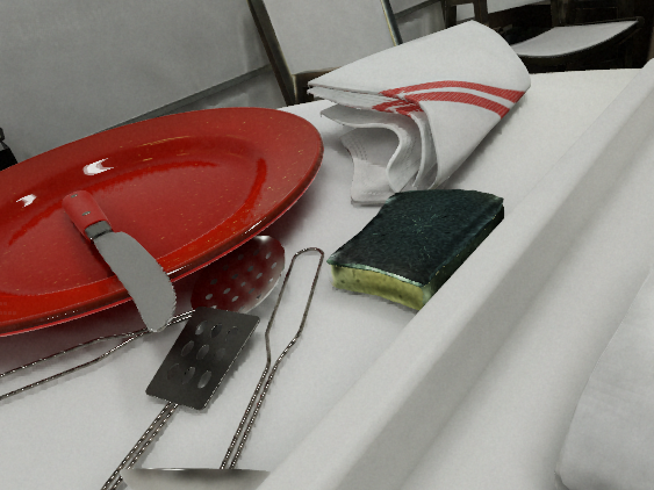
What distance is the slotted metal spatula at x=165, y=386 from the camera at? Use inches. Around 6.4 inches
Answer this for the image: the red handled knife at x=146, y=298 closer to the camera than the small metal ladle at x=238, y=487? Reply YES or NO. NO
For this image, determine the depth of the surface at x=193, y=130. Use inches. Around 14.4 inches
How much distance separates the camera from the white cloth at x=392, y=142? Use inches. Around 12.2 inches
